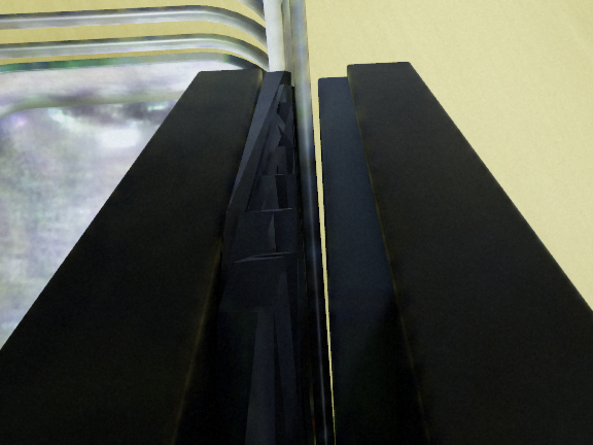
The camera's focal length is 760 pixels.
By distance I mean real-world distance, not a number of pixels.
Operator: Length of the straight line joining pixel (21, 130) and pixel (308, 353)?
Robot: 11.4 cm
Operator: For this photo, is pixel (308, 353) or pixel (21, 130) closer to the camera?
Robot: pixel (308, 353)
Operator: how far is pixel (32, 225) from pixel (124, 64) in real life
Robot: 3.8 cm
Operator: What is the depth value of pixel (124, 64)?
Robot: 15.4 cm
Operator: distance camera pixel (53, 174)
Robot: 16.1 cm
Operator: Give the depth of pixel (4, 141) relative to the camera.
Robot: 16.3 cm
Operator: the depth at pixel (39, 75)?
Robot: 15.6 cm
